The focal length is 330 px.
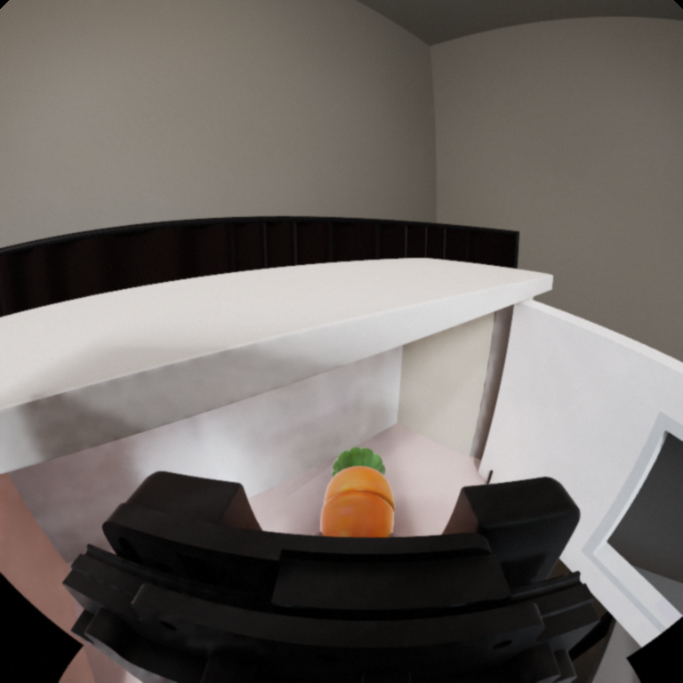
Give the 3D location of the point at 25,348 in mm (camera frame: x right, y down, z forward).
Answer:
(-74, 2, 52)

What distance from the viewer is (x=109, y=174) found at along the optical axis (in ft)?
3.046

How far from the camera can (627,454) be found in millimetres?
96

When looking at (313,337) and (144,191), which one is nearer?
(313,337)

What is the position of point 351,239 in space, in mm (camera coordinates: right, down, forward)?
(37, -369, 1151)

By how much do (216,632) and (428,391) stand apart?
0.762ft

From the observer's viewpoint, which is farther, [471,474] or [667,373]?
[471,474]

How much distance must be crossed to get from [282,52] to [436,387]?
6.030ft

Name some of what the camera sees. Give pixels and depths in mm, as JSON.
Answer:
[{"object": "orange toy carrot", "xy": [364, 496], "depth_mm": 140}]

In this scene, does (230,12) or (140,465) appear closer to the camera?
(140,465)

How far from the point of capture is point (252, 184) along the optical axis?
1354 millimetres

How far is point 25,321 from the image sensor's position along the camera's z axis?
0.078 metres

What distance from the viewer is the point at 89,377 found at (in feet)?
0.129

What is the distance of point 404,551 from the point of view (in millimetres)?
36

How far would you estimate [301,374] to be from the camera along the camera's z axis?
0.210 feet

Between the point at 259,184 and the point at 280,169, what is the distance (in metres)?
0.144

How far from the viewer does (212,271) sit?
2.843 ft

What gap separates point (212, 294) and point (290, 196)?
1581mm
